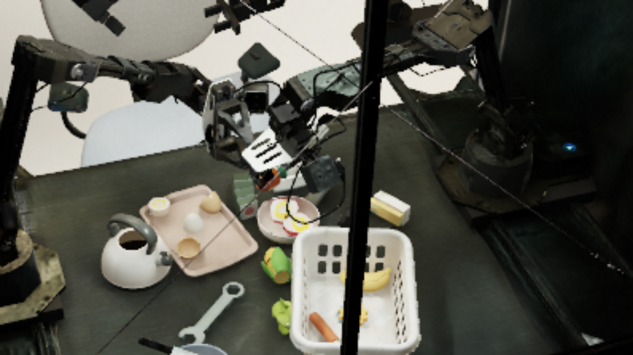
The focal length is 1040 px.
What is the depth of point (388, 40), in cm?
231.0
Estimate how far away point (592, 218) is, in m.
1.952
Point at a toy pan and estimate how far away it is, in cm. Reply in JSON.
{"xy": [267, 223], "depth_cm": 196.9}
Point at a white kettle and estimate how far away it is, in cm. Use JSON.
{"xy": [145, 253], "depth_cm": 182.6}
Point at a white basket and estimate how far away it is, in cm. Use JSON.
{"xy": [371, 341], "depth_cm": 176.1}
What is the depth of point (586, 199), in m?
1.991
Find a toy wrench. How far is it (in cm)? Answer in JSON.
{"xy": [201, 336], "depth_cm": 176.5}
